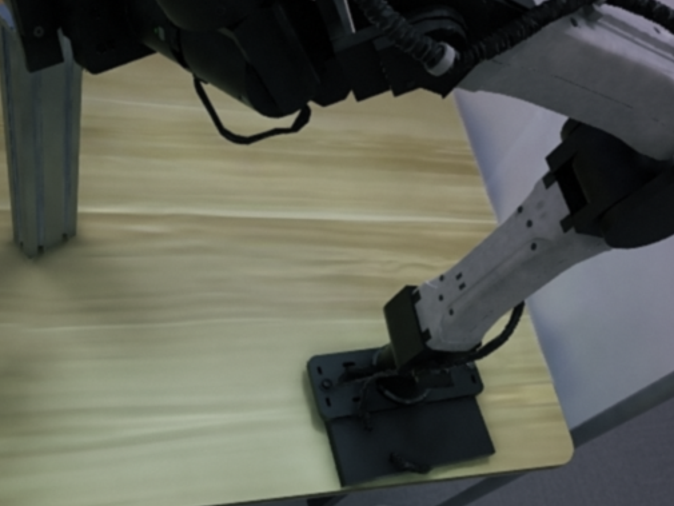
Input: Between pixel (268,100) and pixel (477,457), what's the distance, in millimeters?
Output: roughly 562 millimeters
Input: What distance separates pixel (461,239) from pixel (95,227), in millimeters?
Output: roughly 464 millimeters
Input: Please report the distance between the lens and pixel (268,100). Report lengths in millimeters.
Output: roughly 332 millimeters
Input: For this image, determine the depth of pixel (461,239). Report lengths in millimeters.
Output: roughly 952 millimeters
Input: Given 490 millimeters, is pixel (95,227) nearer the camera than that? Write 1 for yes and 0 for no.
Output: 0
